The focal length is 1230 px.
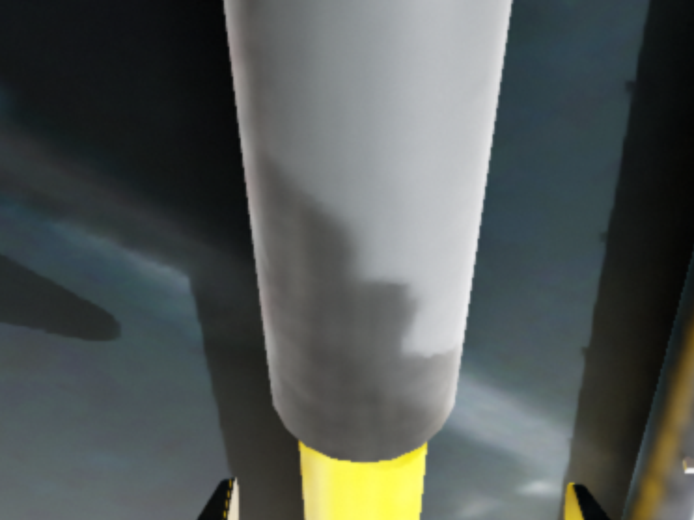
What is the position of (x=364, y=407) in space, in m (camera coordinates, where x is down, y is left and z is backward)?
(0.015, -0.002, -0.129)

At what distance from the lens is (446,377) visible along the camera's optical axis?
5.20 inches

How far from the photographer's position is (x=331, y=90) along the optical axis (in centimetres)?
9.1

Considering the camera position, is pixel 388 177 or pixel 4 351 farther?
pixel 4 351

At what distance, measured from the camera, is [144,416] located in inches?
7.16

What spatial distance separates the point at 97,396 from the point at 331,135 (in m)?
0.094

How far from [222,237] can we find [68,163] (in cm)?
2.1

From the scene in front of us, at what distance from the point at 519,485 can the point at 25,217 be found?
0.308 ft

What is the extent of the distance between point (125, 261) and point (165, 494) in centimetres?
6.2

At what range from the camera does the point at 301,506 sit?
0.204m

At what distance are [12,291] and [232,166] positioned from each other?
3.8 centimetres

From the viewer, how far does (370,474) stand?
148mm

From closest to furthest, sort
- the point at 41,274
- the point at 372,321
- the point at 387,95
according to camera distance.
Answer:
the point at 387,95, the point at 372,321, the point at 41,274

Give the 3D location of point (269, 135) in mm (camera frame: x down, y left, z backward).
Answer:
(-10, 6, -100)

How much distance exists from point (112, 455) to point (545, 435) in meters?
0.067

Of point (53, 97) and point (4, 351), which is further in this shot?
point (4, 351)

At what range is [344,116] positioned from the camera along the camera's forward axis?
0.307 feet

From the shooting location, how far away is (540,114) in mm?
132

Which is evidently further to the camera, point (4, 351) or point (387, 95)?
point (4, 351)

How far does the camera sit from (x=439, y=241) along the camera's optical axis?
0.109m

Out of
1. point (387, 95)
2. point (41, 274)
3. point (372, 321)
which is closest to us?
point (387, 95)

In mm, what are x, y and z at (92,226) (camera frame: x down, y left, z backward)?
(-4, 30, -147)

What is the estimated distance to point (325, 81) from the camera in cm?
9.1
